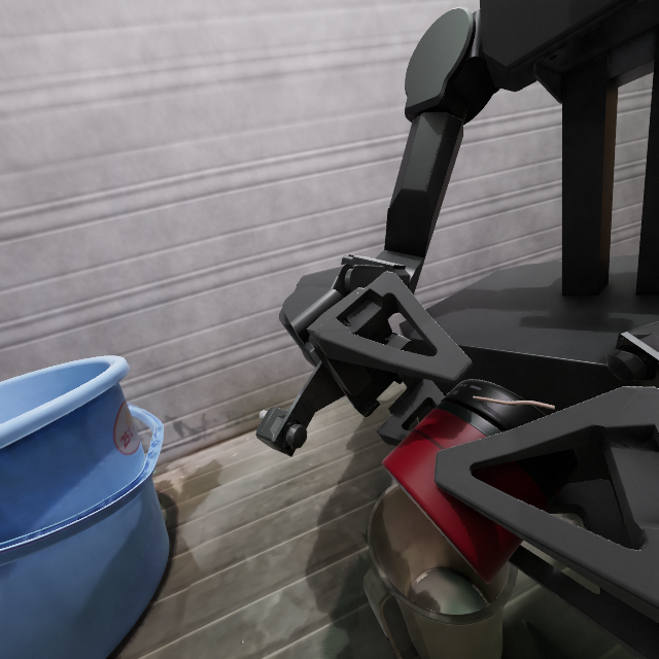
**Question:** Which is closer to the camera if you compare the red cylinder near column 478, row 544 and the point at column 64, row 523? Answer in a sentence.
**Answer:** Looking at the red cylinder near column 478, row 544 and the point at column 64, row 523, the camera sits closer to the red cylinder near column 478, row 544.

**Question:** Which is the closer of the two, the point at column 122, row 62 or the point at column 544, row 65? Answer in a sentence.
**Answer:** From the camera's viewpoint, the closer of the point at column 122, row 62 and the point at column 544, row 65 is the point at column 544, row 65.

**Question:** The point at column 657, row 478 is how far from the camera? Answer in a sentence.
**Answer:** The point at column 657, row 478 lies at roughly 0.083 meters from the camera.

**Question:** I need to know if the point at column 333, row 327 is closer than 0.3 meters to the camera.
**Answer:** yes

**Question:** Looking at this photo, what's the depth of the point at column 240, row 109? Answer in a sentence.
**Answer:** Looking through the camera, the point at column 240, row 109 is about 0.616 meters away.

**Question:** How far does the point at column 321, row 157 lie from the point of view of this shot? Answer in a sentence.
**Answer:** The point at column 321, row 157 is at a depth of 0.681 meters.

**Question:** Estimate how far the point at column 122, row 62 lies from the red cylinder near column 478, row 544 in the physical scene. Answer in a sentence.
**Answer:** Between the red cylinder near column 478, row 544 and the point at column 122, row 62, the distance is 0.906 meters.

